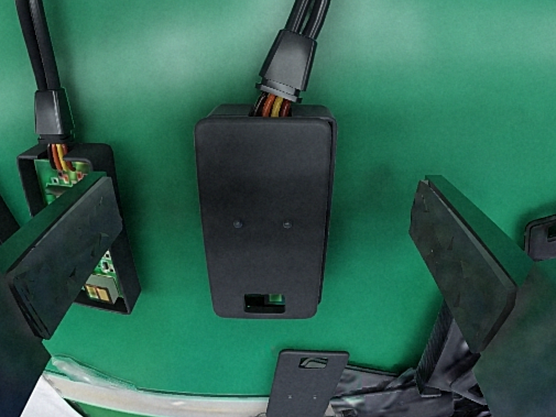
[request] Given the gripper's current pointing direction, how far ahead of the fingertips is the surface at 140,274, in cm? Answer in JSON.
[reply] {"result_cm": 3.1}
[request] Given the gripper's current pointing direction, how far ahead of the fingertips is the black housing cover near 246,156, in cm? Answer in JSON.
[reply] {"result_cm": 1.2}
[request] Given the gripper's current pointing direction, how far ahead of the fingertips is the electronic component near 56,111, in cm? Answer in JSON.
[reply] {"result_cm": 1.8}
[request] What move in the plane at right angles to the fingers makes the tool tip face the electronic component near 56,111 head-on, in cm? Answer in JSON. Count right and down as positive.
[reply] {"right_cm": -6.4, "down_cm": -2.1}
[request] The black housing cover near 246,156 — how much sideways and how much up or down to line up, in cm? Answer in JSON. Count right and down as positive.
[reply] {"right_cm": -0.4, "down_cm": -0.8}
[request] In this picture, the surface at 140,274 is left of the gripper or right? Answer in JSON.
[reply] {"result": "left"}
